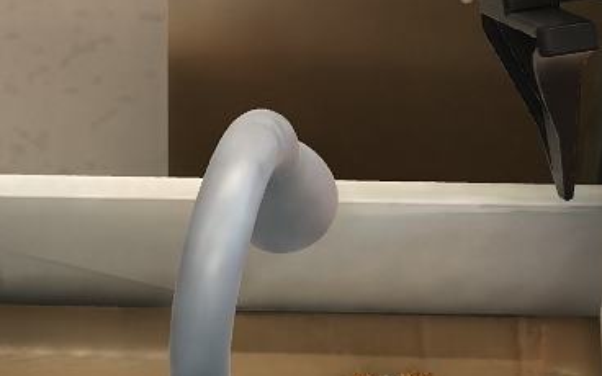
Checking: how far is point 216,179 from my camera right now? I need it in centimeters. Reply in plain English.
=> It's roughly 114 cm from the lens.
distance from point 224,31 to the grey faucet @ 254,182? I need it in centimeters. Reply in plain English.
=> I get 83 cm.
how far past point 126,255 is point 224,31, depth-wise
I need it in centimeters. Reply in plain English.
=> About 52 cm.
